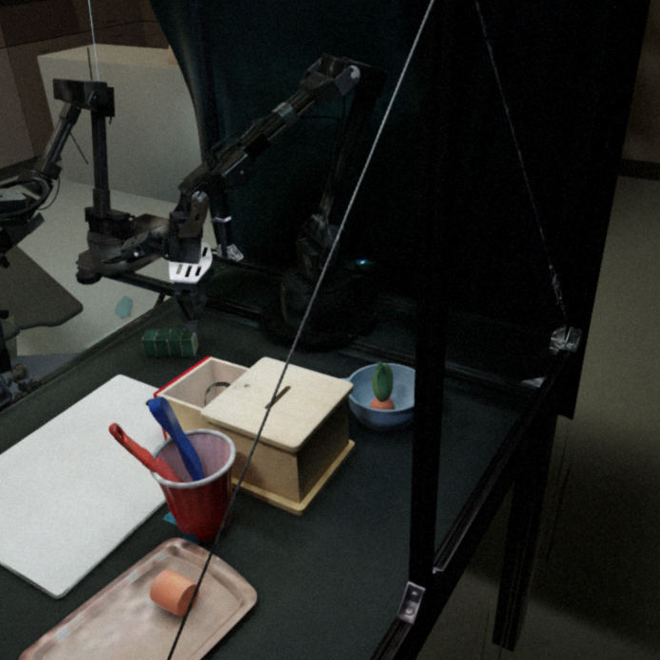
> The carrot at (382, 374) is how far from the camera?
Around 101.6 cm
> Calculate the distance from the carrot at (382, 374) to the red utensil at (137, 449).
Around 38.2 cm
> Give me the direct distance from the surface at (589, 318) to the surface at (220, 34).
Around 83.1 cm
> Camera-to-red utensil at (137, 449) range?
Around 78.1 cm
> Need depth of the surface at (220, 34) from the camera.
Around 129.8 cm
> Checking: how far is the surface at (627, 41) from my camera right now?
Around 96.0 cm
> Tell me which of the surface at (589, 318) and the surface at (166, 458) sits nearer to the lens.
The surface at (166, 458)
